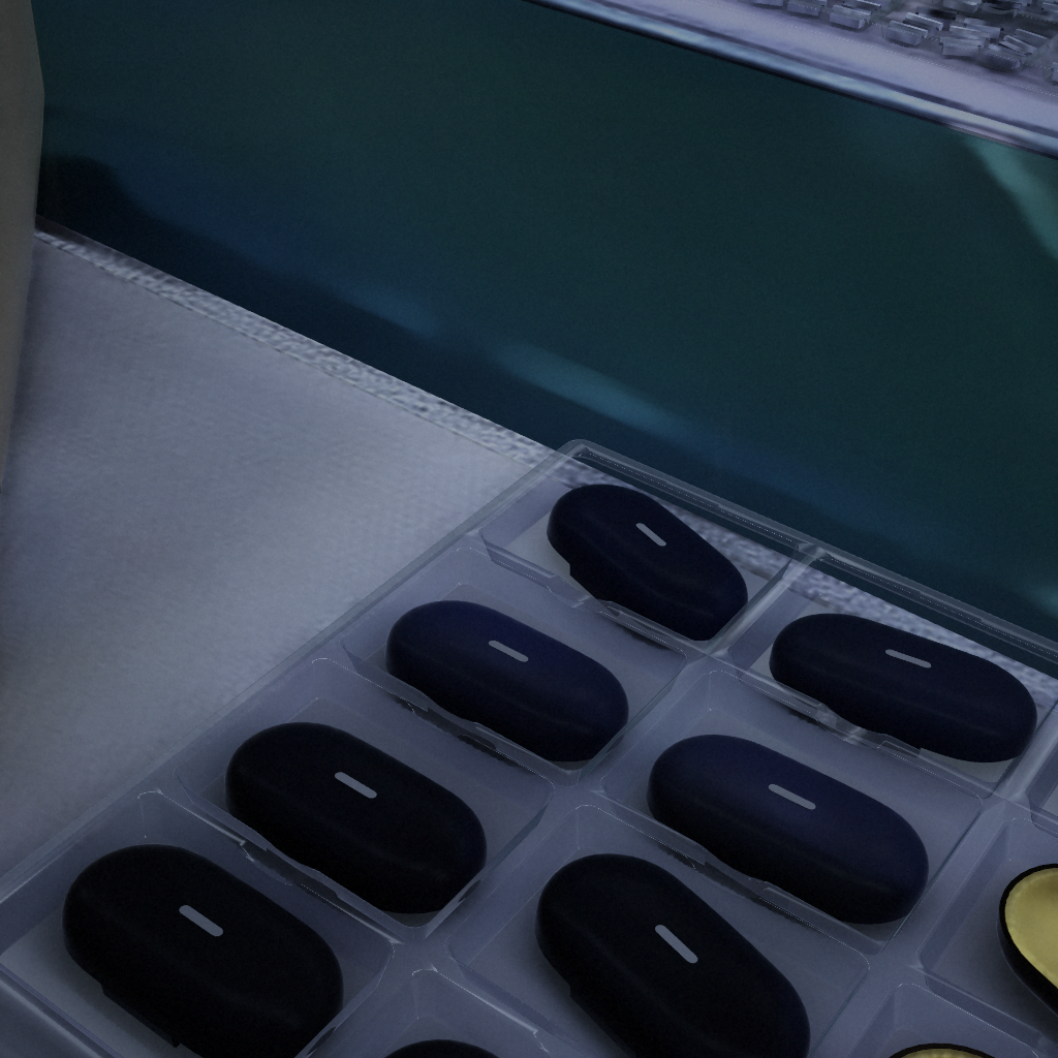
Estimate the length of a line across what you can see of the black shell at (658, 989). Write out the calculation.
Real span ≈ 4.4 cm
Endpoints: (611, 1039), (725, 919)
Apparent span = sqrt((725 - 611)^2 + (1039 - 919)^2) = 166 px
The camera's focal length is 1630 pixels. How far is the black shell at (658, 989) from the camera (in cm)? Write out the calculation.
Distance from the camera = focal length * real span / apparent span = 1630 * 4.4 / 166 = 43.2 cm
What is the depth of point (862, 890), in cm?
44.1
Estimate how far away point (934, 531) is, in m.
0.599
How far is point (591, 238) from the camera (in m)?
0.775
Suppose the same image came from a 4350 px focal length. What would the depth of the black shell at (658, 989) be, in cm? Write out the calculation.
Distance from the camera = focal length * real span / apparent span = 4350 * 4.4 / 166 = 115.3 cm
